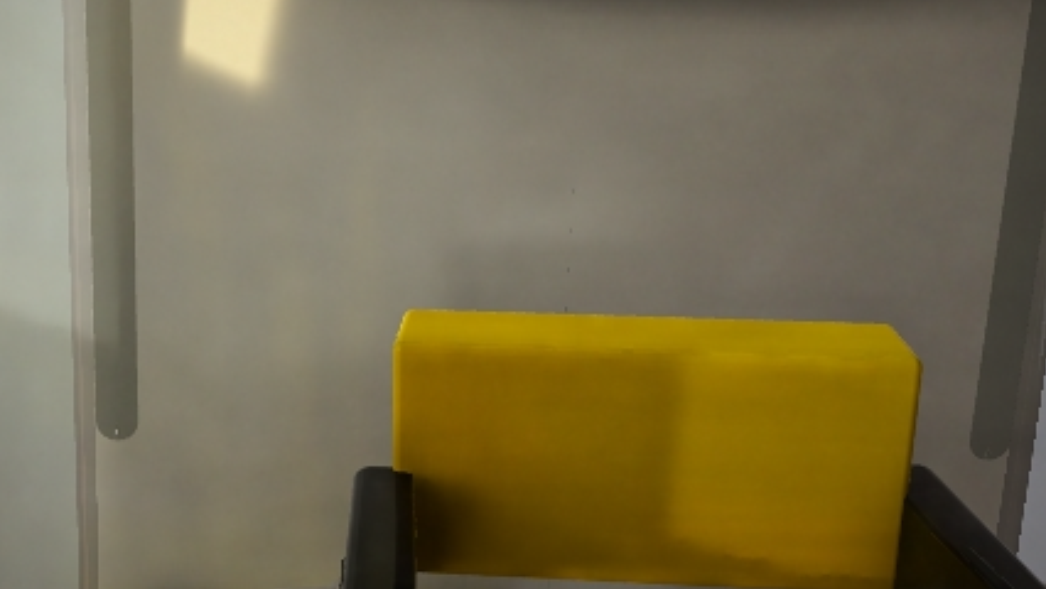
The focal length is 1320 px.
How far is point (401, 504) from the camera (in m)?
0.147
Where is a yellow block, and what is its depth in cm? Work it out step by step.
Location: (750, 469)
Endpoints: (393, 436), (912, 461)
Size in the image = sqrt((912 - 393)^2 + (461 - 436)^2) = 520 px
Real size: about 5.9 cm
Depth = focal length * real size / size in the image = 1320 * 5.9 / 520 = 15.0 cm
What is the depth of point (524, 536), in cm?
15.7
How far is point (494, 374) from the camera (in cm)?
15.2
